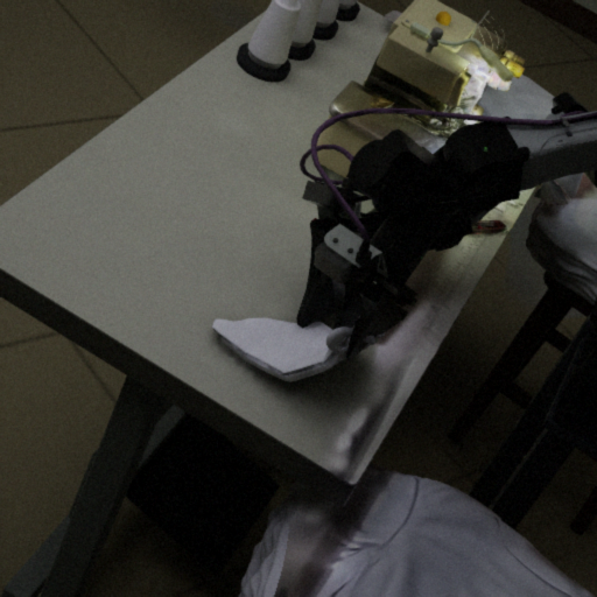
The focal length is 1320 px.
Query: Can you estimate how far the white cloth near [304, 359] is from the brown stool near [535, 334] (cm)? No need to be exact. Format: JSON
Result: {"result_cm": 110}
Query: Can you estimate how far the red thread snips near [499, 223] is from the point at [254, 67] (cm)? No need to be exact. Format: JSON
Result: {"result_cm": 44}
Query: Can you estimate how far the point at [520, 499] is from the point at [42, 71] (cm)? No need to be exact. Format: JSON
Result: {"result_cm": 182}
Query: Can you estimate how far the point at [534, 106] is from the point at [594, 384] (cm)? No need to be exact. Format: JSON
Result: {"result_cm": 64}
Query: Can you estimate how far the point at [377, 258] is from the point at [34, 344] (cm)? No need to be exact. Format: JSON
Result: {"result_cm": 129}
